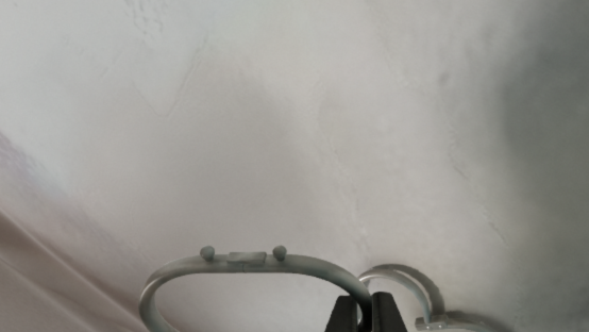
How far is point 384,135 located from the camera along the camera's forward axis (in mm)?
146

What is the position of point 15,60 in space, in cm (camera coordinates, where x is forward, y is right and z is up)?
(20.9, -13.8, 5.3)

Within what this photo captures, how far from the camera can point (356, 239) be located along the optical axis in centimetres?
17.7

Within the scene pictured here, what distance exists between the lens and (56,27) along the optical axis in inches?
7.42

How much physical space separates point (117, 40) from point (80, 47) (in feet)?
0.075

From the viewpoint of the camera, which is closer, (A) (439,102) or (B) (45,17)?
(A) (439,102)

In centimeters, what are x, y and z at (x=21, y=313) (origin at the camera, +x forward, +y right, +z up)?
(33.8, -22.0, -12.1)

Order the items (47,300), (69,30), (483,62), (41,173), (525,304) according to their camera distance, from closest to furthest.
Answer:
(483,62), (525,304), (69,30), (41,173), (47,300)

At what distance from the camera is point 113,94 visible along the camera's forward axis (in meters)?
0.194

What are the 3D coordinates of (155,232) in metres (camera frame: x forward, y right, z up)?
(0.228, -0.078, -0.038)

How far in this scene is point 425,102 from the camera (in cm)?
13.2

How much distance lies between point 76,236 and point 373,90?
0.217 metres

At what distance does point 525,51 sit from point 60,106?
0.217 m

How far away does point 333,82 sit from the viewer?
146 mm

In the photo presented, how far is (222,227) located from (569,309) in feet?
0.538

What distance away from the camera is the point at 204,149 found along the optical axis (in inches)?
7.36

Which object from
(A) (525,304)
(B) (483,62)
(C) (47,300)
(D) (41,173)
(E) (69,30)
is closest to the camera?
(B) (483,62)

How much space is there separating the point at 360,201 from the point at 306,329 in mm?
95

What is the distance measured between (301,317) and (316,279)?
32mm

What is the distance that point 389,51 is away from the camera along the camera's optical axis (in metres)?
0.130

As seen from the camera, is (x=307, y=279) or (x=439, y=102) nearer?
(x=439, y=102)

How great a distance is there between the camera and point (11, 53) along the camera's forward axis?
20.8 centimetres

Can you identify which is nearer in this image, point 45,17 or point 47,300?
point 45,17
